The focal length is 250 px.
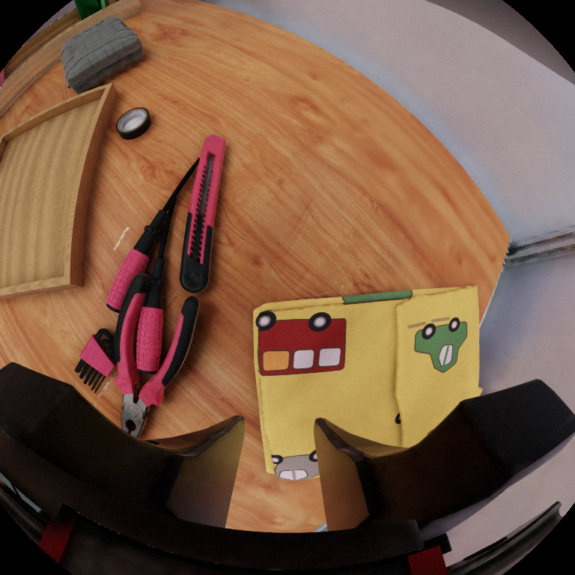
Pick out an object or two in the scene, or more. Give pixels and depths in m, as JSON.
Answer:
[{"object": "grey tool case", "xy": [137, 52], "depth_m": 0.189}, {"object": "wooden tray wall", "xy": [87, 159], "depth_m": 0.173}]

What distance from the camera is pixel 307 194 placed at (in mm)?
232

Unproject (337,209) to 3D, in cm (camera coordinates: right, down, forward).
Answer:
(5.0, -7.8, 23.6)

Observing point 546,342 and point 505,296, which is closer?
point 546,342

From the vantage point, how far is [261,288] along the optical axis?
0.215m

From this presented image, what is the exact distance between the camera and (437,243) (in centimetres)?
25.7

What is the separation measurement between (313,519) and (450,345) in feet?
0.858

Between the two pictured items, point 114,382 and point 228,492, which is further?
point 114,382

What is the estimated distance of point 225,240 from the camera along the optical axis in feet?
0.701

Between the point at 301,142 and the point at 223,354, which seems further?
the point at 301,142

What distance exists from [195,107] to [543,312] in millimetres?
539

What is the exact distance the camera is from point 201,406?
196 mm

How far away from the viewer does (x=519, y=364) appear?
0.216m

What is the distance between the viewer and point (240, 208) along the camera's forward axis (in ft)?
0.718

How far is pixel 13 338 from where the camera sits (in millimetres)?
156

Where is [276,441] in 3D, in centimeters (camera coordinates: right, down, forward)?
(-0.9, 13.3, 18.5)

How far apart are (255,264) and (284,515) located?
0.278m

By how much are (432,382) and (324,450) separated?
0.667 ft
